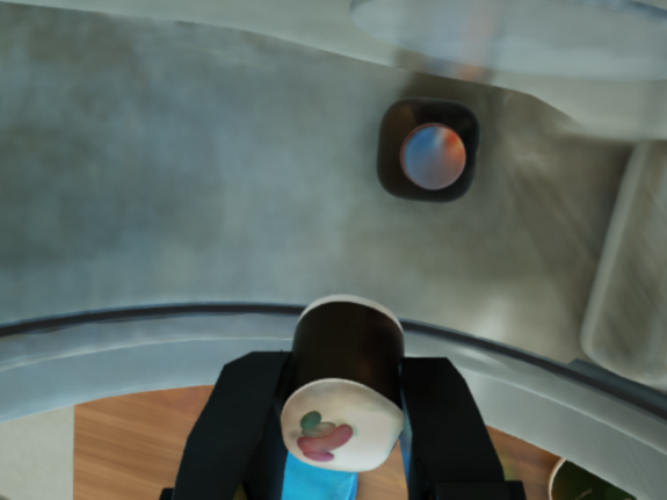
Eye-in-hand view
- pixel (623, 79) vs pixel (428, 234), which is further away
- My answer is pixel (428, 234).
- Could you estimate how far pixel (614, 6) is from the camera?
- Somewhere near 2.5 cm.
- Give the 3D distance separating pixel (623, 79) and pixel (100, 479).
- They're about 40.7 cm apart.
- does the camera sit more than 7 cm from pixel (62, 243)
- Yes.
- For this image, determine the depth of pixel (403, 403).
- 11.1 cm.
